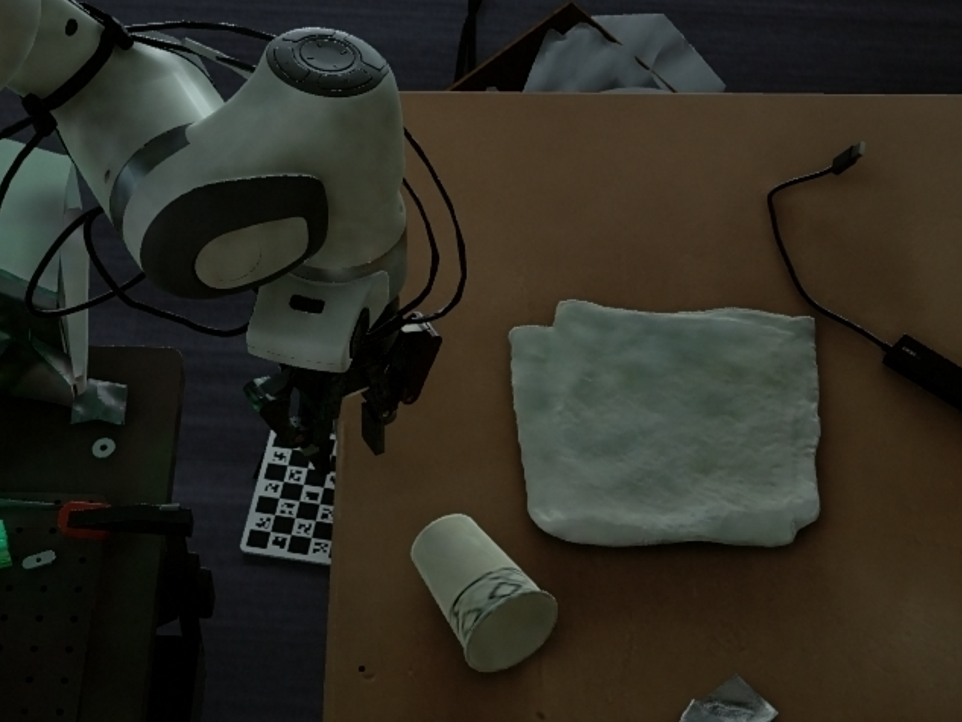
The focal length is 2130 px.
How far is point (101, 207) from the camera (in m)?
1.284
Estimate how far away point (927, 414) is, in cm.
160.3
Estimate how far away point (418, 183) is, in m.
1.738
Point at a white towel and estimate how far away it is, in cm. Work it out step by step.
Pixel: (602, 467)
Edges: (516, 423), (820, 423)
Size in the image = 820 - 516 = 304 px
True size ~ 22.5 cm
Depth = focal length * true size / size in the image = 2130 * 22.5 / 304 = 157.6 cm
